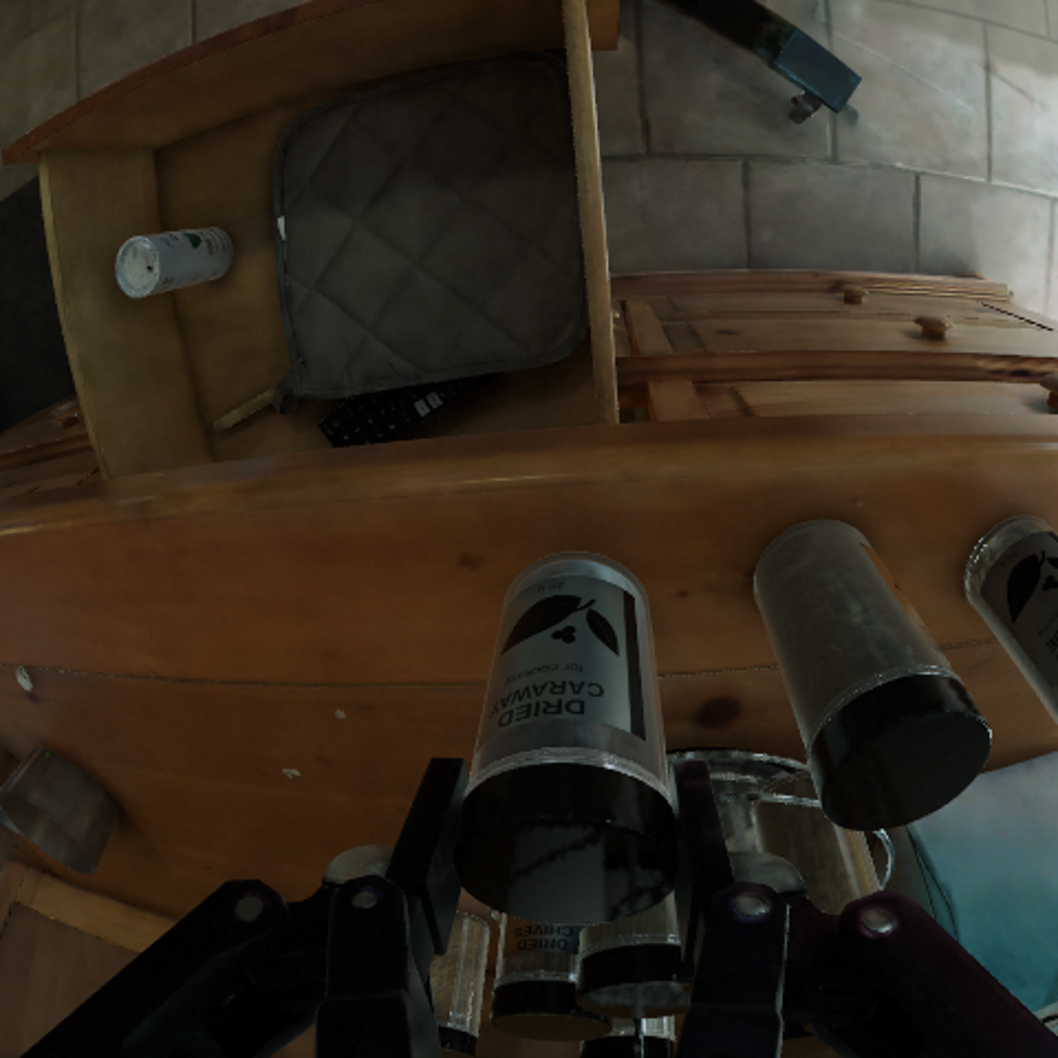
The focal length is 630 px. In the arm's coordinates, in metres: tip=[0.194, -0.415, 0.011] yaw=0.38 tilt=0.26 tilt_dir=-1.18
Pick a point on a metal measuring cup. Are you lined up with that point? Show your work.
Metal measuring cup: pixel (82, 805)
Going straight down, the gripper lands at: (578, 613)
Error right in the image ~ -0.310 m
Error up in the image ~ -0.165 m
Image right, in the arm's axes = (cos(yaw), sin(yaw)) = (cos(0.38), sin(0.38)) = (0.929, 0.371)
Image up, in the arm's axes = (-sin(yaw), cos(yaw)) = (-0.371, 0.929)
Move = error right * image right + error up * image up = -0.310 * (0.929, 0.371) + (-0.165) * (-0.371, 0.929) = (-0.227, -0.268) m
Goal = tip + move = (0.194, -0.415) + (-0.227, -0.268) = (-0.033, -0.683) m
Length of the move = sqrt((-0.227)**2 + (-0.268)**2) = 0.351 m
Lined up (within 0.02 m)? 0.351 >= 0.02, so no
